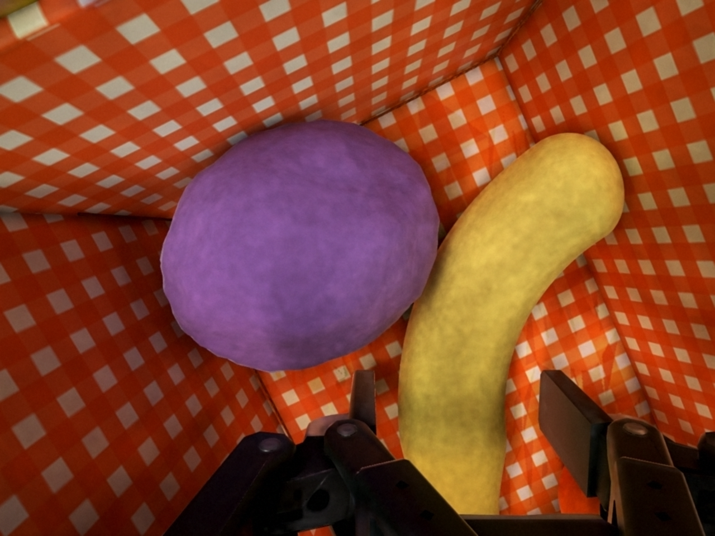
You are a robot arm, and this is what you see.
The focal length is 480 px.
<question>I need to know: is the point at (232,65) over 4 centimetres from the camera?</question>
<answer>yes</answer>
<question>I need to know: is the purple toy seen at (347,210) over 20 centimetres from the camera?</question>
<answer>no</answer>
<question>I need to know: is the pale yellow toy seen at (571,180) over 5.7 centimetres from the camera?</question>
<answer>yes</answer>
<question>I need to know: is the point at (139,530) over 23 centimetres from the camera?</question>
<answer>no</answer>
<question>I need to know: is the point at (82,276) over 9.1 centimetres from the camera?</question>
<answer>yes</answer>
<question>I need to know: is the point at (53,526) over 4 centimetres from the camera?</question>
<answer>yes</answer>
